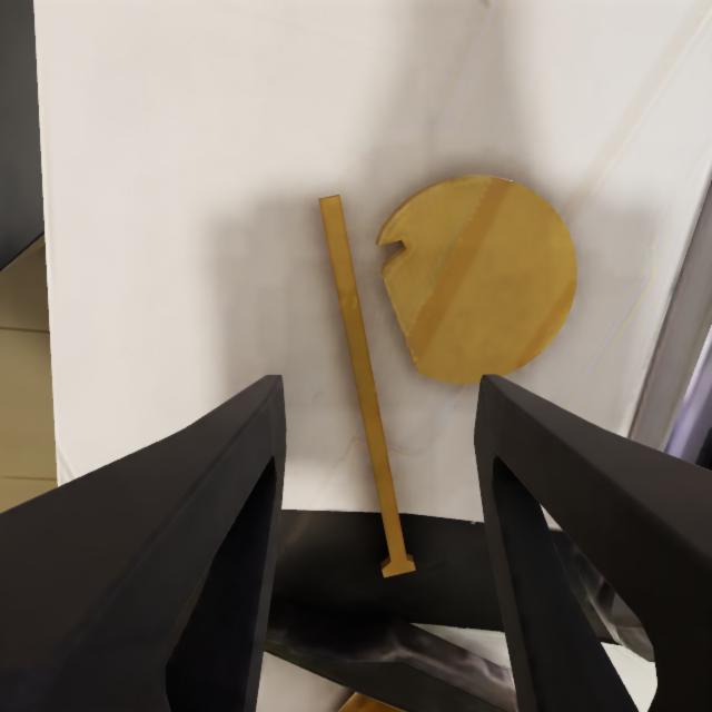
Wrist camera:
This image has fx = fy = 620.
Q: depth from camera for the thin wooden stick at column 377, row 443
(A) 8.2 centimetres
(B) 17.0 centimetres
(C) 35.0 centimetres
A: (B) 17.0 centimetres
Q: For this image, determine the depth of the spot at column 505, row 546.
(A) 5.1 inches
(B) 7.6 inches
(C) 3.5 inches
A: (C) 3.5 inches
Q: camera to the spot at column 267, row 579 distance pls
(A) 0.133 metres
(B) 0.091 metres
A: (B) 0.091 metres
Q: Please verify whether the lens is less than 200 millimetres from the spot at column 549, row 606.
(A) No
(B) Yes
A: (B) Yes
